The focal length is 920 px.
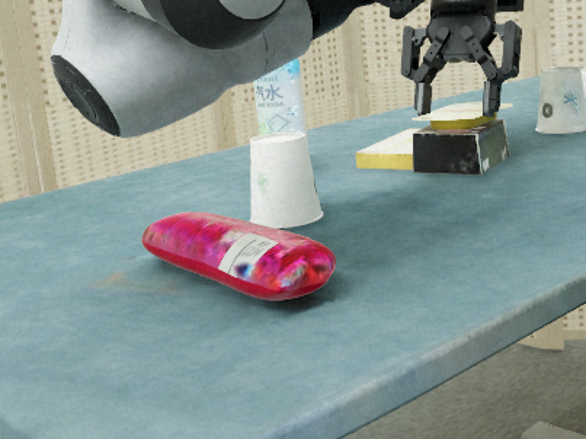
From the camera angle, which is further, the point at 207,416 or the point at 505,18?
the point at 505,18

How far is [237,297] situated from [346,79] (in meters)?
1.690

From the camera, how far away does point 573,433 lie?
1794 mm

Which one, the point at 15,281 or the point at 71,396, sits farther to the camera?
the point at 15,281

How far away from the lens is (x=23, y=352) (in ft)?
2.108

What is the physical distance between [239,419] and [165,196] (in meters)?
0.575

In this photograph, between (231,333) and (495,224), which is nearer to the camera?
(231,333)

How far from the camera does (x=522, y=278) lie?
66.8 cm

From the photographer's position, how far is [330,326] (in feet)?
2.041

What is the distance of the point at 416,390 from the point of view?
0.560m

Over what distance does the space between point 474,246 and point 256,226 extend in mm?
183

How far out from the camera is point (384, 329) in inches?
23.85

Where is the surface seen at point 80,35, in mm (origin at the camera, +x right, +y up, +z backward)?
(-138, 120, -614)

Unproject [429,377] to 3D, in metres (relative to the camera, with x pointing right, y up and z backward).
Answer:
(0.085, -0.098, -0.567)

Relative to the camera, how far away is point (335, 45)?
2.284 metres

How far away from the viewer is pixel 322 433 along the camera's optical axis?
1.693 feet

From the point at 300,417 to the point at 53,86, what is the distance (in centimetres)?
126.7
